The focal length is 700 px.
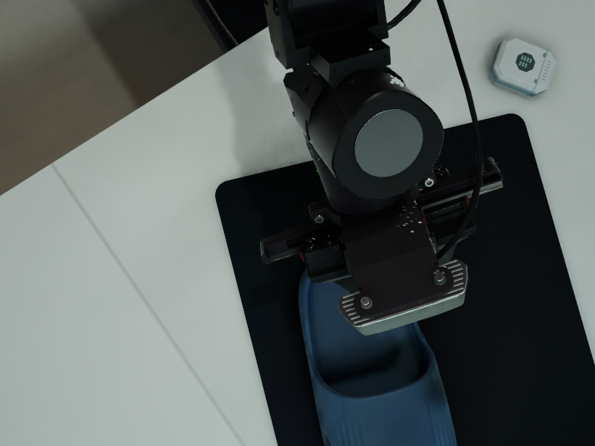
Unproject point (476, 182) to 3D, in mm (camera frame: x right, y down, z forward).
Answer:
(115, -26, 455)

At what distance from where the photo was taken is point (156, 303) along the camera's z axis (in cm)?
61.8

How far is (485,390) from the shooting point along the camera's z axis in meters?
0.633

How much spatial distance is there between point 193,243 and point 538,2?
1.325ft

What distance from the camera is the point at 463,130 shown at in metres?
0.662

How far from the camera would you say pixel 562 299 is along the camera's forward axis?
2.136 feet

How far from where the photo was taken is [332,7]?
38.3 centimetres

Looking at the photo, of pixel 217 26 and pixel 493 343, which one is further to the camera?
pixel 217 26

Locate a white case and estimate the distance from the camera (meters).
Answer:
[518, 64], 0.655 meters

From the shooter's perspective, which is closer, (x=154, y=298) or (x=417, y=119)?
(x=417, y=119)

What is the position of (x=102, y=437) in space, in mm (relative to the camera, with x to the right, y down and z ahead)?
(-168, 185, 600)

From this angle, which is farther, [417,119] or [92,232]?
[92,232]

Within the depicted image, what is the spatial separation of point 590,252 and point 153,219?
0.406 meters

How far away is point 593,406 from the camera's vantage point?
2.103 ft

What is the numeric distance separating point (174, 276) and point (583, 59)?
0.441 m

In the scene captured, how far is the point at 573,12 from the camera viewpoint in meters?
0.691

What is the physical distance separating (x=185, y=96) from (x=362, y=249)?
284 mm

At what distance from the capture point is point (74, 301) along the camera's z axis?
61.2 cm
